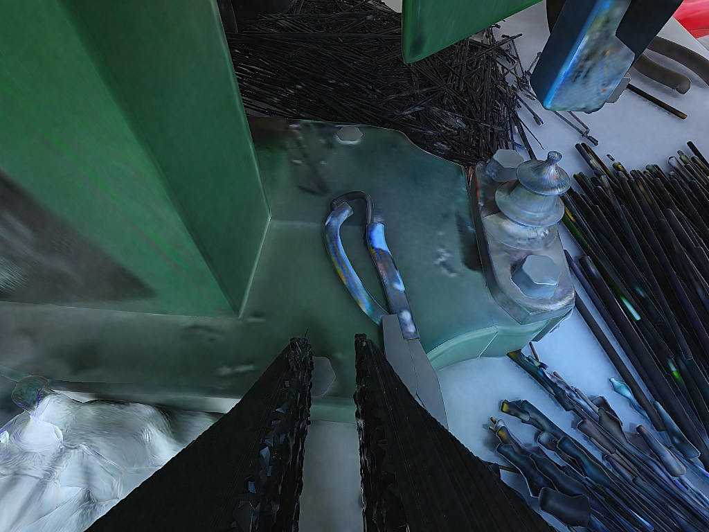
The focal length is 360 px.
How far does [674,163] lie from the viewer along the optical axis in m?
0.209

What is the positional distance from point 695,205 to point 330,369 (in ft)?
0.695

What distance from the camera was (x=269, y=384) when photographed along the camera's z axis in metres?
0.068

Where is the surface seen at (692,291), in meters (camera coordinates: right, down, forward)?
(0.142, 0.011, 0.149)

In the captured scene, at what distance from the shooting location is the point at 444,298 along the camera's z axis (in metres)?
0.135

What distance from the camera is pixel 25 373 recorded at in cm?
11.7

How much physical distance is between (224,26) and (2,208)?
0.832 ft

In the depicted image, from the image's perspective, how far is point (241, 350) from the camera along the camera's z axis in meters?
0.122

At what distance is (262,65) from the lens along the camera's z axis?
233 millimetres

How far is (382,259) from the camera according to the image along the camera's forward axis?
13.9 cm

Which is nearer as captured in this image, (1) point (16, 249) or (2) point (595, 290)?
(1) point (16, 249)

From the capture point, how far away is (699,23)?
568 mm

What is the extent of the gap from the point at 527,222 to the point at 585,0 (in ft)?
0.216

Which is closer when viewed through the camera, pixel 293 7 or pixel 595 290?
pixel 595 290

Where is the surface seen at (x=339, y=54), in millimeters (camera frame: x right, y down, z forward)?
(-10, -140, 235)

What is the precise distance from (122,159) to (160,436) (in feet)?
0.305

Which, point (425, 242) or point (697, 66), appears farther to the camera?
point (697, 66)

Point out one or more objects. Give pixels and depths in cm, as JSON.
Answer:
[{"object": "thin black strip", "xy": [703, 334], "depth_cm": 13.4}]
